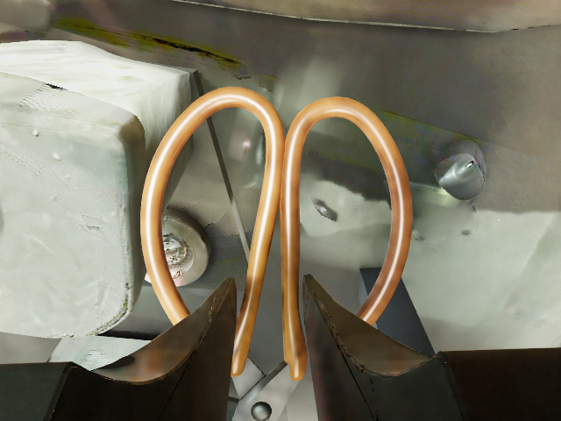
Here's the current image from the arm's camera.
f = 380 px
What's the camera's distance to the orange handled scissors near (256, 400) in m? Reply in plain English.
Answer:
Somewhere near 0.150 m.
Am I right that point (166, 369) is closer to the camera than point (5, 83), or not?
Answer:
yes
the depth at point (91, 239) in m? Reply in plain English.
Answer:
0.185 m.
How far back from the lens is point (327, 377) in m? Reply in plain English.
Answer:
Estimated at 0.099 m.
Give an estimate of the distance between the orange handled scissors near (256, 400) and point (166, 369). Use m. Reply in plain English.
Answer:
approx 0.094 m
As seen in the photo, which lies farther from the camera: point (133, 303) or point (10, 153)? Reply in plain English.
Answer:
The farther one is point (133, 303).
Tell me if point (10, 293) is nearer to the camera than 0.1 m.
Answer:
no
